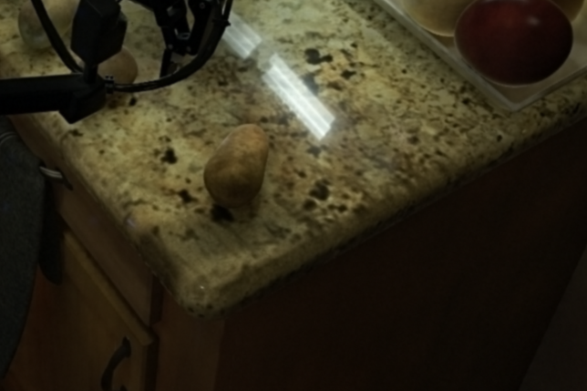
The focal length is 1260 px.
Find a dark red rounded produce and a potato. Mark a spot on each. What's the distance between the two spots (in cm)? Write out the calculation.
Dark red rounded produce: at (488, 36), depth ≈ 118.5 cm
Potato: at (239, 155), depth ≈ 111.3 cm
Difference across the image ≈ 26.3 cm
Depth difference = 118.5 − 111.3 = 7.2 cm
Distance = √(difference across the image² + depth difference²) = √(26.3² + 7.2²) = 27.3 cm
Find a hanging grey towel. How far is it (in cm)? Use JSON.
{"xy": [15, 250], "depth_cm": 135.4}
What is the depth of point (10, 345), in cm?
143.5
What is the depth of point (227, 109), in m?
1.21
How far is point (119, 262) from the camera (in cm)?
124.6
